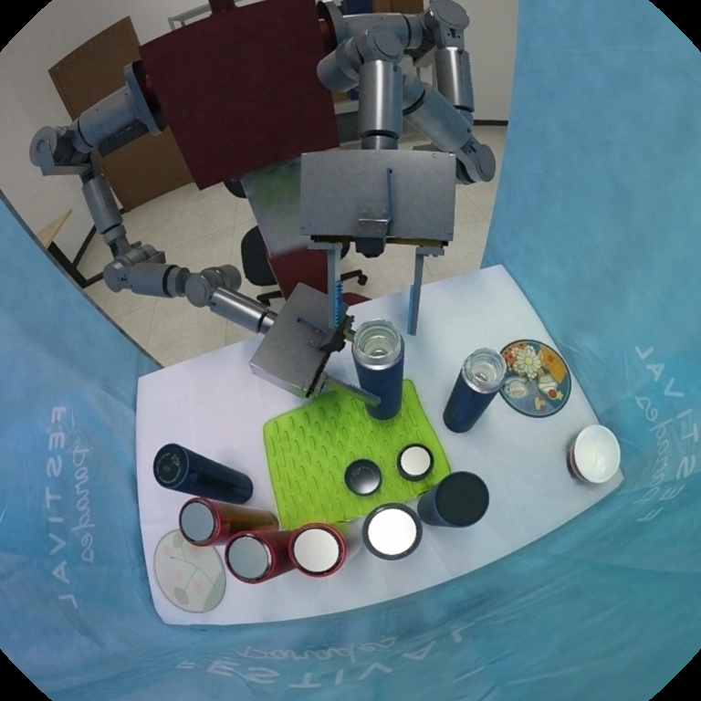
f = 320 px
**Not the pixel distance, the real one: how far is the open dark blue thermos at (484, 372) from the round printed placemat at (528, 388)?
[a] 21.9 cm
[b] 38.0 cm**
a

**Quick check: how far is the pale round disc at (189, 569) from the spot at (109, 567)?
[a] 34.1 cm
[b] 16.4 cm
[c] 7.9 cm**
b

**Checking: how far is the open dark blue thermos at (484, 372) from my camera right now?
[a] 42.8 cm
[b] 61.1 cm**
a

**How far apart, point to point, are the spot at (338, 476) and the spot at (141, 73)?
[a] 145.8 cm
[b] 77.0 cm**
b

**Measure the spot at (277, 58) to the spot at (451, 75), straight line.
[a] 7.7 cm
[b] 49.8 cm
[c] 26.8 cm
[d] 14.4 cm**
c

